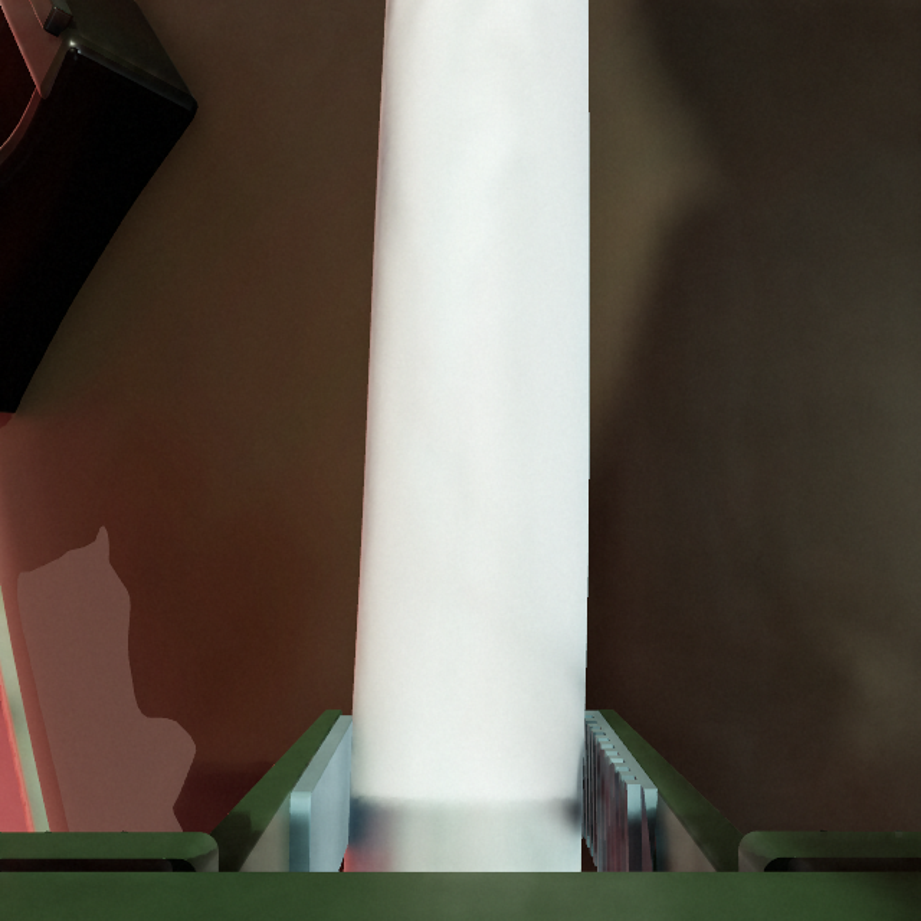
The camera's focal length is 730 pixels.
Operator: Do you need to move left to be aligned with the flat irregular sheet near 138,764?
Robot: yep
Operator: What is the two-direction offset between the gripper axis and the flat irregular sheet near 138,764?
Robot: Move the gripper 12 centimetres to the left and 4 centimetres down.
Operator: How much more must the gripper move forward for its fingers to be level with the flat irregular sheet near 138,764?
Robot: 13 centimetres in the pointing direction.
